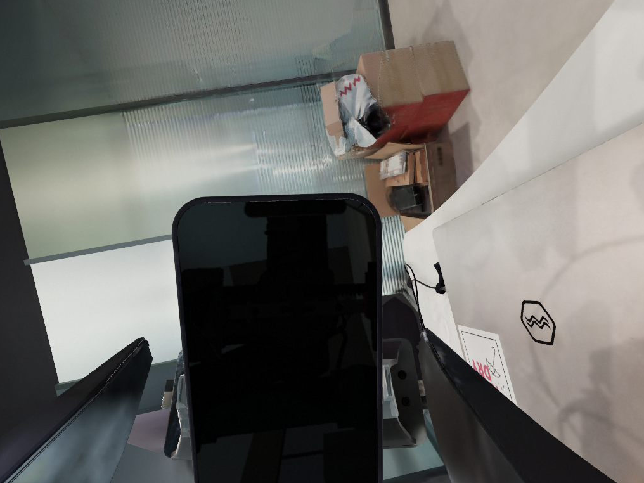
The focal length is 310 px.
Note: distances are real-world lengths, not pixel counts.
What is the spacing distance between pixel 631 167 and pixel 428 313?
17.09 inches

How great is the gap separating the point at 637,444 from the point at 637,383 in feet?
0.141

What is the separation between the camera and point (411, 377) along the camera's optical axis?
196 mm

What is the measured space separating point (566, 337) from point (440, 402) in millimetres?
215

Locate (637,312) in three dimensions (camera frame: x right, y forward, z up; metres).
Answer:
(0.183, 0.180, -0.041)

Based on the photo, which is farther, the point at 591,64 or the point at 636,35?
the point at 591,64

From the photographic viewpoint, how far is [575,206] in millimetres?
206

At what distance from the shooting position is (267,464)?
0.131 metres

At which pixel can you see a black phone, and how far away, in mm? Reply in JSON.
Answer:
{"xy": [250, 395], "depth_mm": 127}

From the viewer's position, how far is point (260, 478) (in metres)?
0.132

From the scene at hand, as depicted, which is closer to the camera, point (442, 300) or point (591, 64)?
point (591, 64)

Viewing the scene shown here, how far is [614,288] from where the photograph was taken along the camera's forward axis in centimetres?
19.1

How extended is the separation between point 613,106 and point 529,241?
105mm

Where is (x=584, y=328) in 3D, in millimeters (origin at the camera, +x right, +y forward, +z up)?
(184, 218, -61)

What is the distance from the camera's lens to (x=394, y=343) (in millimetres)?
203

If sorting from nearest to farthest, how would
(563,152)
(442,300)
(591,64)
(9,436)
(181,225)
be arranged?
(9,436), (181,225), (591,64), (563,152), (442,300)

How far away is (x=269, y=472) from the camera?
0.431ft

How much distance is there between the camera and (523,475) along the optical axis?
56 millimetres
